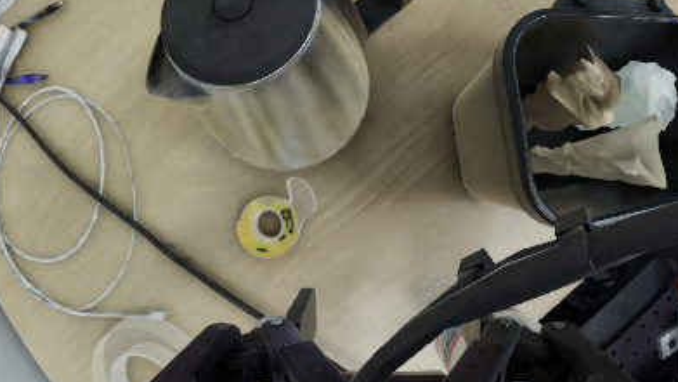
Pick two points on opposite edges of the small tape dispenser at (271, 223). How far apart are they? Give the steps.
True size ≈ 7.7 cm
Endpoints: (246, 249), (309, 185)
Apparent size = √((309 - 246)² + (249 - 185)²) = 90 px
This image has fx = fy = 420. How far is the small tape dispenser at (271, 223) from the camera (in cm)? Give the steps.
Depth = focal length × true size / apparent size = 420 × 7.7 / 90 = 35.9 cm
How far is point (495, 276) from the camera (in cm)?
5.2
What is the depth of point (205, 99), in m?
0.188
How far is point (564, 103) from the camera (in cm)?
24.6
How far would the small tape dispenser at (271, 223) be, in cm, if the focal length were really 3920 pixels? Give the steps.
Depth = focal length × true size / apparent size = 3920 × 7.7 / 90 = 335.4 cm
